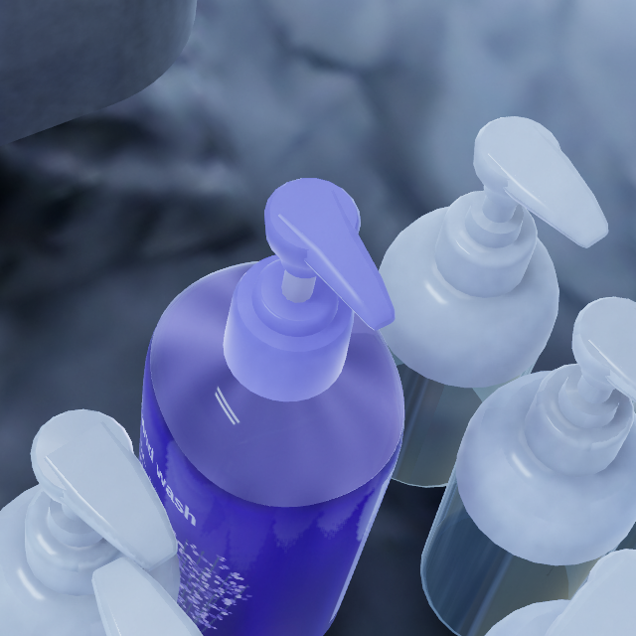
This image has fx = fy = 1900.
point [400, 440] distance from point [493, 363] (mm): 68
point [50, 68] depth (from camera) (mm): 569
which farther point [289, 344] vs point [426, 357]: point [426, 357]
